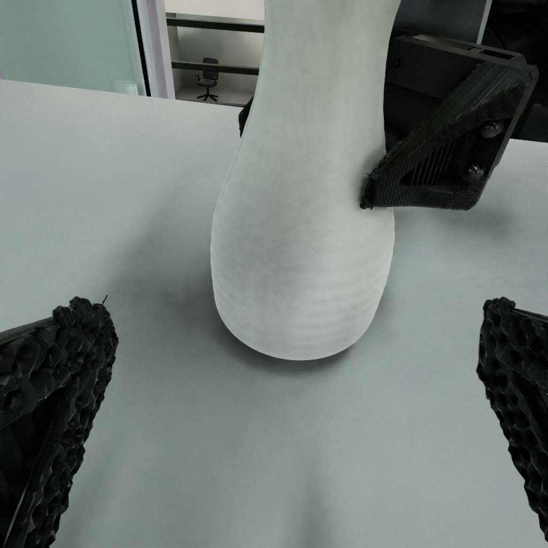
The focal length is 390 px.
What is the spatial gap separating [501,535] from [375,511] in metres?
0.055

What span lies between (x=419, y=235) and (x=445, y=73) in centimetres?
16.9

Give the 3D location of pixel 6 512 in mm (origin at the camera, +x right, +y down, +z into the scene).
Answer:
(-47, 42, 68)

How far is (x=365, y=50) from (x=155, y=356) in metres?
0.190

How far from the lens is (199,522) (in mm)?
173

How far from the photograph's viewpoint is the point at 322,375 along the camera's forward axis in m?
0.231

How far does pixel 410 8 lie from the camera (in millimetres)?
211

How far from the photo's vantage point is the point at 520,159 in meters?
0.461

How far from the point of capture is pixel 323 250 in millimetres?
170

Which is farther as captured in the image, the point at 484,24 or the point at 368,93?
the point at 484,24

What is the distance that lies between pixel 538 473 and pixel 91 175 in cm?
40.5

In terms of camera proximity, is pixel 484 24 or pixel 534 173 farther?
pixel 534 173

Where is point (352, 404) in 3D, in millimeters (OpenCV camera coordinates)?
(44, 72, 218)

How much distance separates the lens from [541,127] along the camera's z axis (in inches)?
55.59

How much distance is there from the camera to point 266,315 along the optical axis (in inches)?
7.58

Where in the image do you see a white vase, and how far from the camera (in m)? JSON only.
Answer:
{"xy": [267, 248], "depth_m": 0.174}

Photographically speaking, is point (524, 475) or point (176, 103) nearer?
point (524, 475)

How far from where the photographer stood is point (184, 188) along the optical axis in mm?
376
